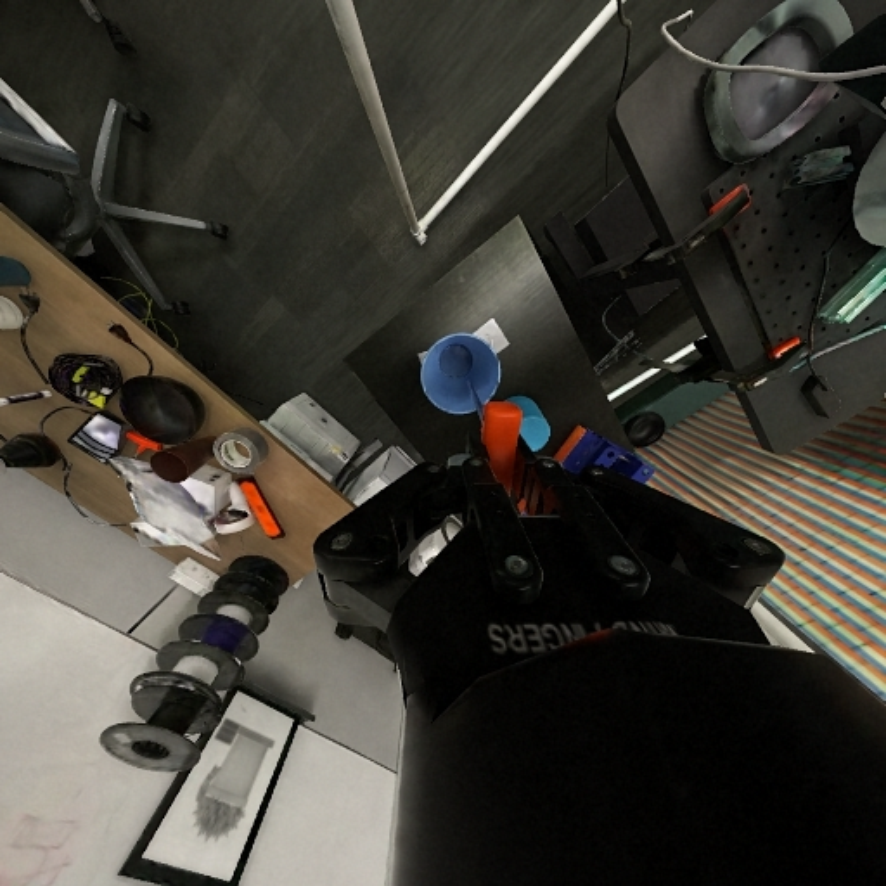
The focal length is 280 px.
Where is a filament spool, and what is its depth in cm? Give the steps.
Location: (241, 606)
Edges: (202, 597), (269, 621)
Apparent size = sqrt((269 - 202)**2 + (621 - 597)**2) = 71 px
Physical size ~ 19.6 cm
Distance from the camera = focal length * physical size / apparent size = 280 * 19.6 / 71 = 77.3 cm
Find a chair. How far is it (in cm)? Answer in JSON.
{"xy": [21, 184], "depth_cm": 70.3}
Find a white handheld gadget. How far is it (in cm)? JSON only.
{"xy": [241, 504], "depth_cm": 79.0}
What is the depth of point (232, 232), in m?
1.176
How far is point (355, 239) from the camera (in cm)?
118.8
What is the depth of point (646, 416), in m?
1.263
